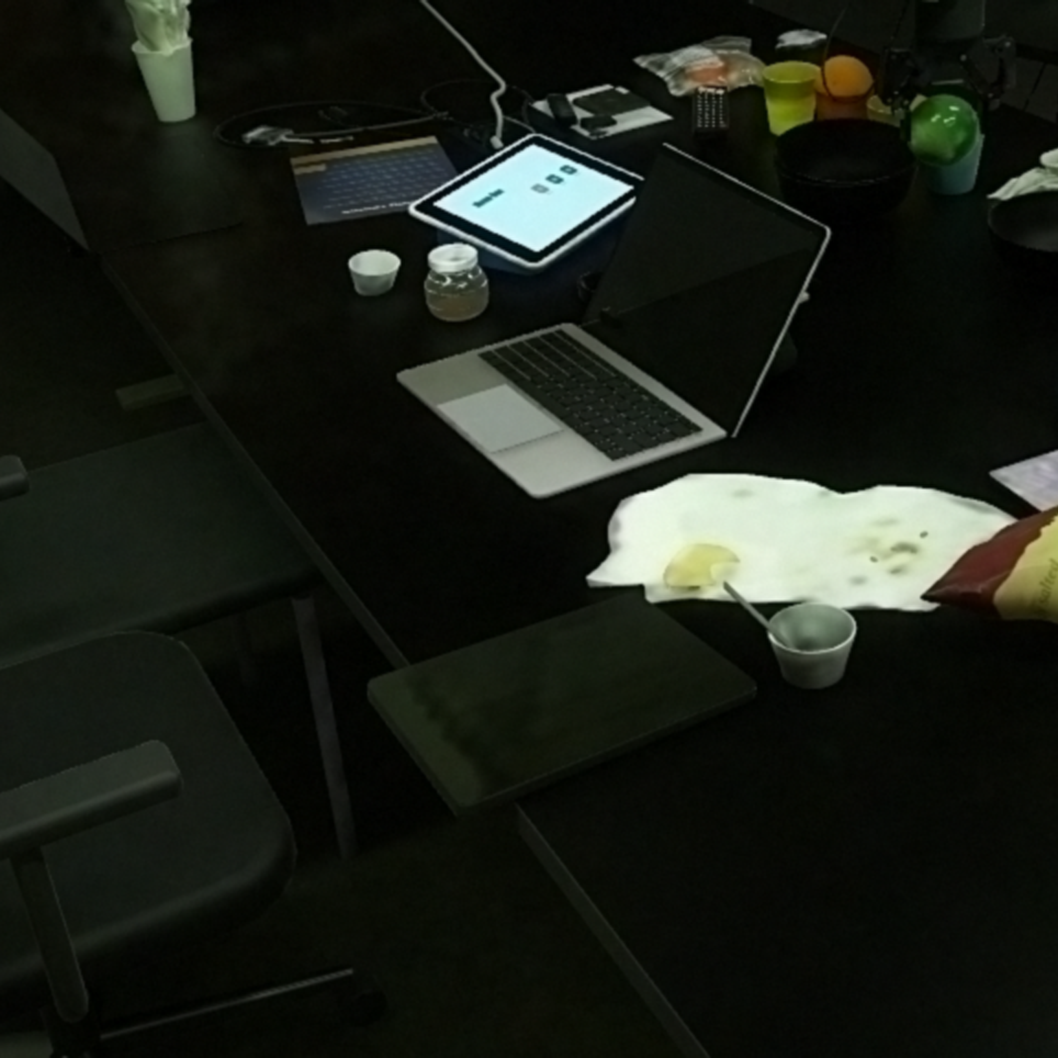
Estimate the green ball at 950,140's real width, not how big it looks in the image.

I'd put it at 0.07 m.

Estimate how far from the lens the green ball at 950,140 is.

About 1.90 m from the camera.

I'd like the distance from the camera to the tablet at 546,210.

Around 2.08 m.

Depth-wise, which is further back, the dark rectangular slab at 625,669 or the open laptop at 715,309?

The open laptop is the more distant one.

